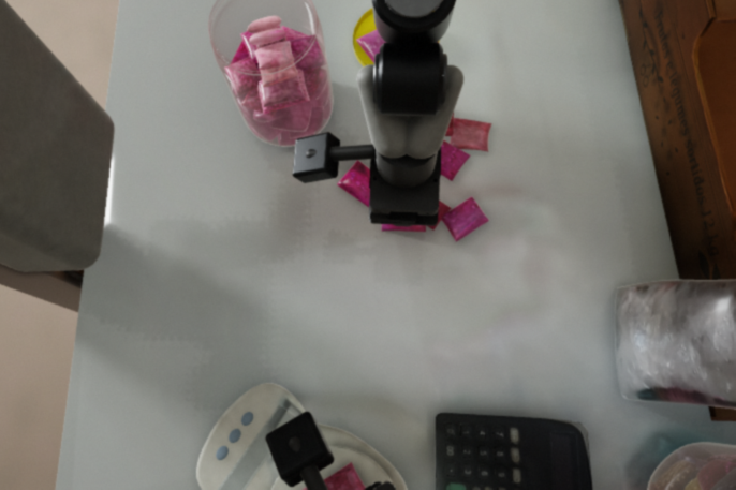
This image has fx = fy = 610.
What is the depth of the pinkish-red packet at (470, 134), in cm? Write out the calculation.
True size ~ 4.1 cm
Opposite edges: (454, 132), (488, 137)
Size in the image = sqrt((488 - 454)**2 + (137 - 132)**2) = 34 px
Depth = focal length * true size / size in the image = 610 * 4.1 / 34 = 73.6 cm
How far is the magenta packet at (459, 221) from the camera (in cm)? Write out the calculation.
True size ~ 4.6 cm
Opposite edges: (448, 229), (480, 208)
Size in the image = sqrt((480 - 448)**2 + (229 - 208)**2) = 38 px
Depth = focal length * true size / size in the image = 610 * 4.6 / 38 = 73.8 cm
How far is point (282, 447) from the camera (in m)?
0.476
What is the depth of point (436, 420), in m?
0.655
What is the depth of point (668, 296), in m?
0.586
